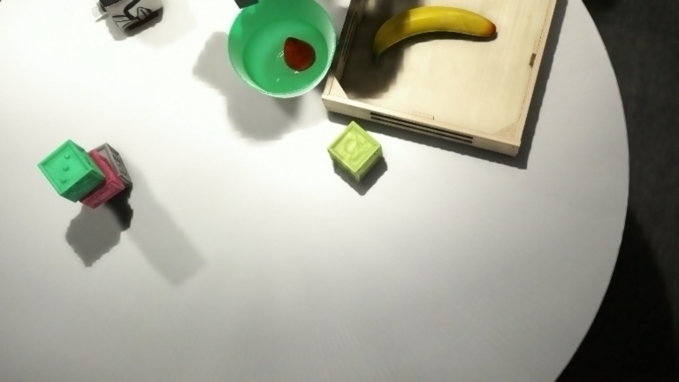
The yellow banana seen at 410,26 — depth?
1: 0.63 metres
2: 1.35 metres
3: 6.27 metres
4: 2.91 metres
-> 2
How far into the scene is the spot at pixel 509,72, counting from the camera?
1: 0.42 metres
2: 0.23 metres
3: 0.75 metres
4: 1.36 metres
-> 4
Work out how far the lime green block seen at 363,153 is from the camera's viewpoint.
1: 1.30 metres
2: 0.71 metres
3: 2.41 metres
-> 1
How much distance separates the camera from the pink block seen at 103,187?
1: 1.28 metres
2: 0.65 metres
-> 1
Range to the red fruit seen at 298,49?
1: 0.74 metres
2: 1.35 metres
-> 2
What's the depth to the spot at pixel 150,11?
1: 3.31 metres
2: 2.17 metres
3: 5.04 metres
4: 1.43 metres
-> 4
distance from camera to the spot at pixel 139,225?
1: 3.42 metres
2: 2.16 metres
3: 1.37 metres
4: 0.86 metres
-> 3
